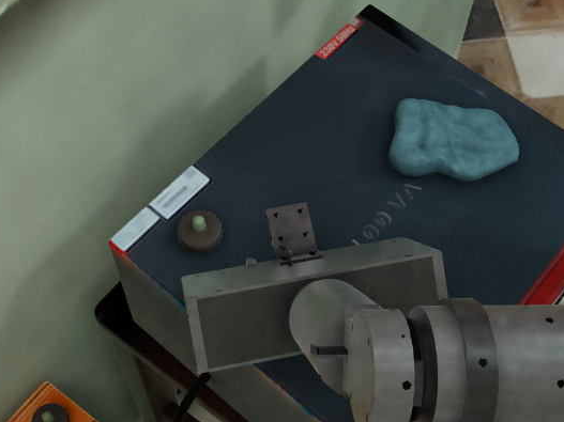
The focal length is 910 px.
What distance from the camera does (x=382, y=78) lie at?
2.656 ft

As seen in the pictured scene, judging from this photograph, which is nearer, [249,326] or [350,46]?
[249,326]

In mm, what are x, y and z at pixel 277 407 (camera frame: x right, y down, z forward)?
(-3, 153, 708)

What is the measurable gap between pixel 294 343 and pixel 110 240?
0.856ft

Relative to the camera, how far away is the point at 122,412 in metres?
1.168

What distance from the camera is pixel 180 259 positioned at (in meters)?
0.717

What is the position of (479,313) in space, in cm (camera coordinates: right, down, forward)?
(8.1, 4.2, 36.9)

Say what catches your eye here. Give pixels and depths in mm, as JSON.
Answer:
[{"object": "blue cloth", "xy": [421, 143], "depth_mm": 749}, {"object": "black cable", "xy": [189, 395], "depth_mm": 787}]

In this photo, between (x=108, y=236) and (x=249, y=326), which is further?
(x=108, y=236)

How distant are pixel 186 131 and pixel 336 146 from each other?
6.60 inches

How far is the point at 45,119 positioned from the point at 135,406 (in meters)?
0.623

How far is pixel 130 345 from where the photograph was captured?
0.872 m

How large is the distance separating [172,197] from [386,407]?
419 millimetres

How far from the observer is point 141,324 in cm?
84.5

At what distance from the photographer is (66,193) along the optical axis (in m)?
0.748

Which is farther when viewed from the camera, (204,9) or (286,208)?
(204,9)

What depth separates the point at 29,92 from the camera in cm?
63.1

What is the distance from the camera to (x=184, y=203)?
742 mm
